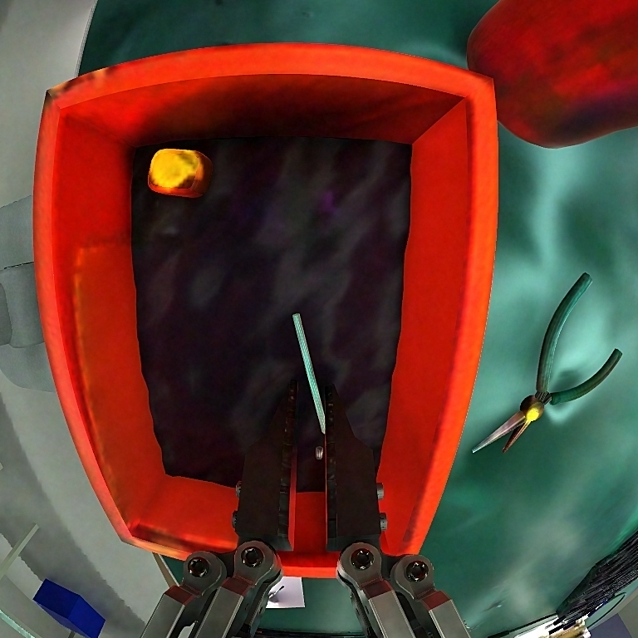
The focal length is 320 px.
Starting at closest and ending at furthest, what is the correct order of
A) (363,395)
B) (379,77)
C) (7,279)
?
(379,77), (363,395), (7,279)

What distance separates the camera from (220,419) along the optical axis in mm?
130

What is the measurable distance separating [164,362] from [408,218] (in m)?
0.113

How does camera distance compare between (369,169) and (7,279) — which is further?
(7,279)

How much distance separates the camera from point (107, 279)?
0.326ft

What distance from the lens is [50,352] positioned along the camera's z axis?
78mm

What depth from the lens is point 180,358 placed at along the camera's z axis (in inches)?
4.92

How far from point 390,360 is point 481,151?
0.279 ft

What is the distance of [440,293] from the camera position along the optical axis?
0.087 meters

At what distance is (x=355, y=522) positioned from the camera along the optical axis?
7.0 centimetres

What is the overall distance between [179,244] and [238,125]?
50mm

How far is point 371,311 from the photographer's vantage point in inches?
4.77

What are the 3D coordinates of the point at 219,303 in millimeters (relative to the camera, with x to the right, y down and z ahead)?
(-38, -6, 120)

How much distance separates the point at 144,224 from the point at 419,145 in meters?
0.108

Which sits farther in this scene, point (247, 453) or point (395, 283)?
point (395, 283)

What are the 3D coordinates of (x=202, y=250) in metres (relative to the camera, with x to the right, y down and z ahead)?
(-0.044, -0.026, 0.113)

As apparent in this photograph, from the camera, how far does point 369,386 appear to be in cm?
13.0
